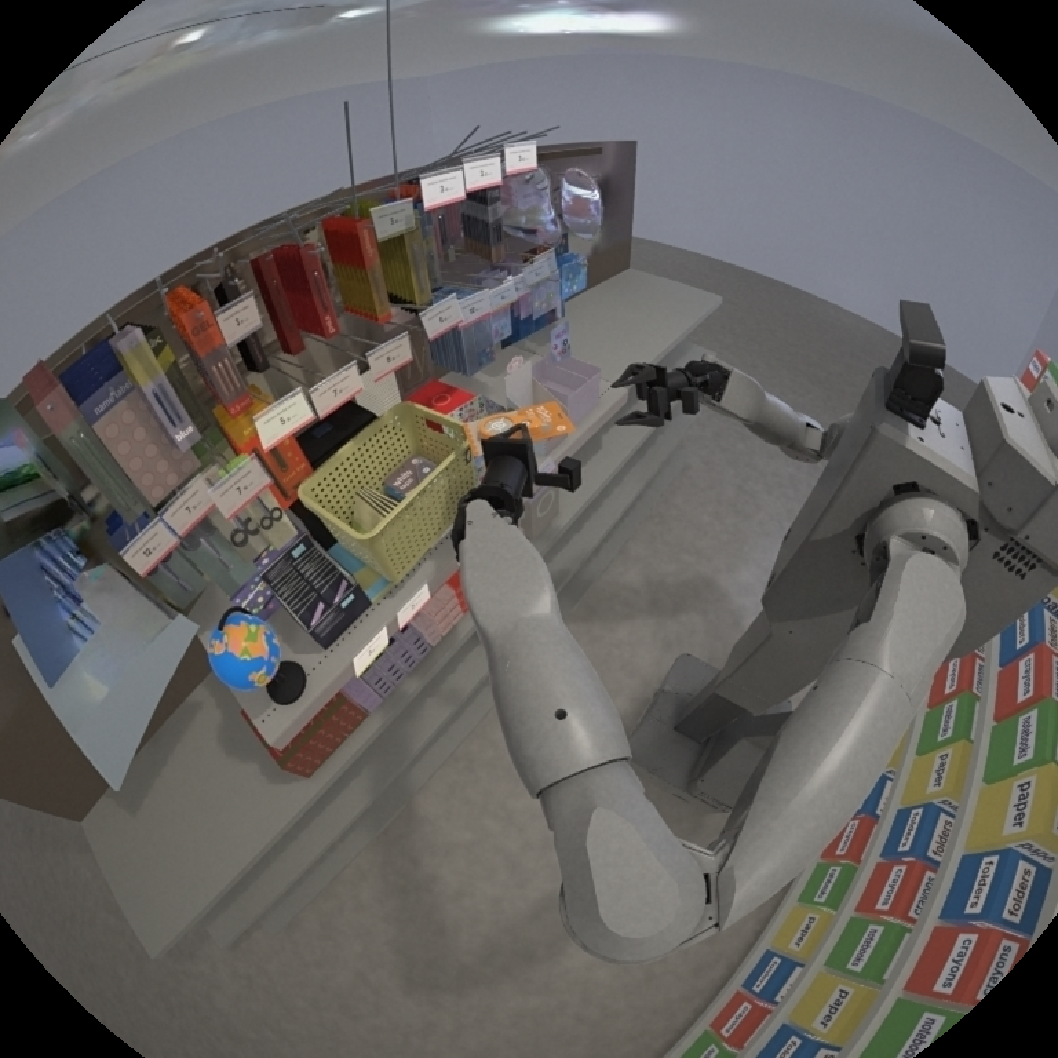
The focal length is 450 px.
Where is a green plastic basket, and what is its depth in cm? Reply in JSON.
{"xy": [379, 562], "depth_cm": 76.9}
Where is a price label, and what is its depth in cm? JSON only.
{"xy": [400, 353], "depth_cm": 70.9}
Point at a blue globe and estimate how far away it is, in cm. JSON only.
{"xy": [251, 664], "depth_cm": 59.7}
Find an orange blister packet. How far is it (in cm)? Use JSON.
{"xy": [539, 419], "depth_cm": 69.9}
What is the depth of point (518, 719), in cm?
35.8
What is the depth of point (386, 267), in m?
0.720
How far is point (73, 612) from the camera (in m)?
0.438
